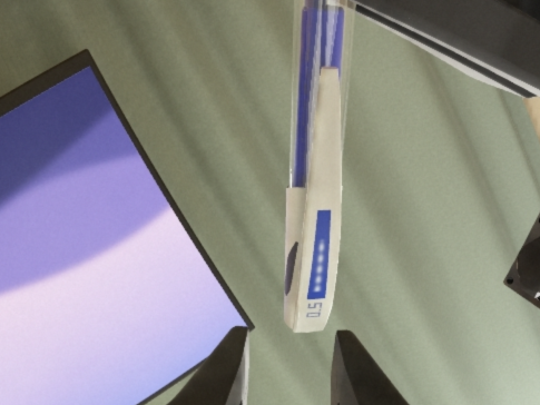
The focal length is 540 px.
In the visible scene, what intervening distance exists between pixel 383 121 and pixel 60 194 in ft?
1.604

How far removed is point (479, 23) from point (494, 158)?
2.890 feet

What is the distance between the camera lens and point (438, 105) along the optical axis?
0.787m

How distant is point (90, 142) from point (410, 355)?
59.7 centimetres

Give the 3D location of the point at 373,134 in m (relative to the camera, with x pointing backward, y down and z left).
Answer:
(-0.789, -0.100, -0.153)

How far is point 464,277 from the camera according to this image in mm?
868

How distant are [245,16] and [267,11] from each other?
3.4cm

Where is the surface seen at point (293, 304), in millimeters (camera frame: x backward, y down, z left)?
(-94, 18, -4)

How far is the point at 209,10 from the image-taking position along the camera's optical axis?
2.198 feet

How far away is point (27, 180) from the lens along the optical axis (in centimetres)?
46.5

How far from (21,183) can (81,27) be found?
0.222 m

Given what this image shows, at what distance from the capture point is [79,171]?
48.3 centimetres

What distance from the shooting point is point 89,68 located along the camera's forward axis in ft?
1.565

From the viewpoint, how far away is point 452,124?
0.808 m

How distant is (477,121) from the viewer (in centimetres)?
85.9

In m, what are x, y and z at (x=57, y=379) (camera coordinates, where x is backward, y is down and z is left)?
(-0.489, 0.179, 0.206)

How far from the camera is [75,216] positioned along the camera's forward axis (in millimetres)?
485
